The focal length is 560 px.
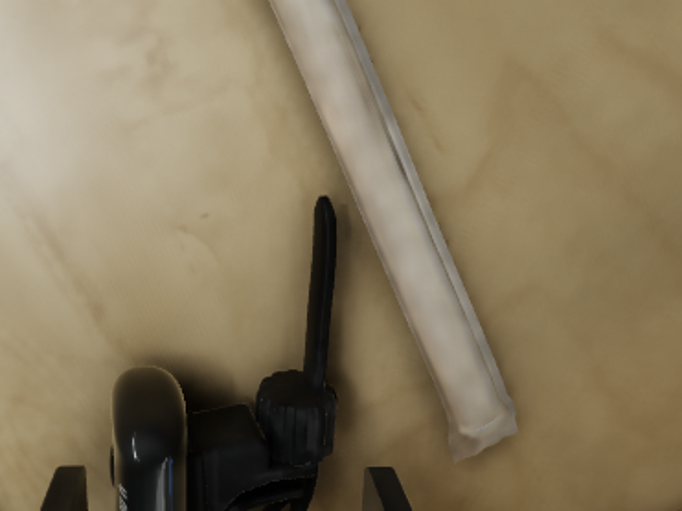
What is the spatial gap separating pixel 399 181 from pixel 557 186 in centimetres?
4.7

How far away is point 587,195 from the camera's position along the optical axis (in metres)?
0.170

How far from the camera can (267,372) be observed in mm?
164

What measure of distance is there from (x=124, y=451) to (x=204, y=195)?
0.215 feet

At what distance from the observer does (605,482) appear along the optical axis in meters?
0.197

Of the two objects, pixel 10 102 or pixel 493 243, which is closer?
pixel 10 102

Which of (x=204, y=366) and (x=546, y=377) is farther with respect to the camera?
(x=546, y=377)

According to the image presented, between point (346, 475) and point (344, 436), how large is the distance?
0.013 meters

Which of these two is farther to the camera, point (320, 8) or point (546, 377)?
point (546, 377)

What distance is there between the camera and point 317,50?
13.1 centimetres

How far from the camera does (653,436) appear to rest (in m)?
0.196

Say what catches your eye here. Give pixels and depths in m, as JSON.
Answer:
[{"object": "wrapped straw", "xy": [420, 247], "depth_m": 0.150}]

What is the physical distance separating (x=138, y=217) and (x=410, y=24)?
0.086 metres

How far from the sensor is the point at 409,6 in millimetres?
145

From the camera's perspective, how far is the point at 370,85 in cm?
14.4

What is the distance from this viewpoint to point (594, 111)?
0.164 meters

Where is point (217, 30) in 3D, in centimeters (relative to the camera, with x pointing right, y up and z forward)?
(-3.2, 5.7, 13.5)

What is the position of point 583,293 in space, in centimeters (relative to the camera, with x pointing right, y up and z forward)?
(6.4, -0.9, 17.8)
